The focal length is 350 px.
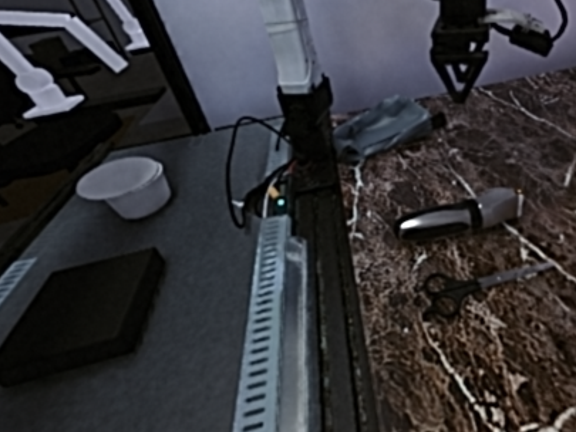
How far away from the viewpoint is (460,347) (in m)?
0.340

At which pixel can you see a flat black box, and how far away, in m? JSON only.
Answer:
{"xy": [101, 310], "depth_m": 0.472}

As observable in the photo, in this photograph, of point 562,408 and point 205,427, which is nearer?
point 562,408

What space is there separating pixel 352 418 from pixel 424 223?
0.208 m

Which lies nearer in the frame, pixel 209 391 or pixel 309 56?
pixel 209 391

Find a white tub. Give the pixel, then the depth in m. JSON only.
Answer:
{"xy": [127, 202], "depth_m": 0.617}

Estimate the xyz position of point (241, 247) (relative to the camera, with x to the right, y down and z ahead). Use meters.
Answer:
(-0.055, 0.034, 0.529)

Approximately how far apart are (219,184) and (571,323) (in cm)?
55.2

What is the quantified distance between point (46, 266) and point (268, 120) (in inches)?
17.84

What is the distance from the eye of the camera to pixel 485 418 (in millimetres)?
298

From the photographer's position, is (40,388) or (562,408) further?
(40,388)

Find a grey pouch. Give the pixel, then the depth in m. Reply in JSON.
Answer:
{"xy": [376, 125], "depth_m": 0.656}

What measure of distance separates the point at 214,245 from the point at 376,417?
31.2cm

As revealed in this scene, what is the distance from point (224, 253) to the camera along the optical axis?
53.1 cm

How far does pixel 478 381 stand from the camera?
0.316 metres

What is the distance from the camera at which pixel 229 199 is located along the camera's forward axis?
52.1cm

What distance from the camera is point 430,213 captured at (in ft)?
1.359

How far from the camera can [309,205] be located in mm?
556

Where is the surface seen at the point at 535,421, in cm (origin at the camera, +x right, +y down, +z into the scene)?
(20.4, 16.5, 28.2)

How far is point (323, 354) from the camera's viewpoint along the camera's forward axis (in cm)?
39.3

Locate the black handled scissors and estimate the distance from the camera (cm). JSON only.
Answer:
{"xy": [467, 289], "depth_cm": 36.8}
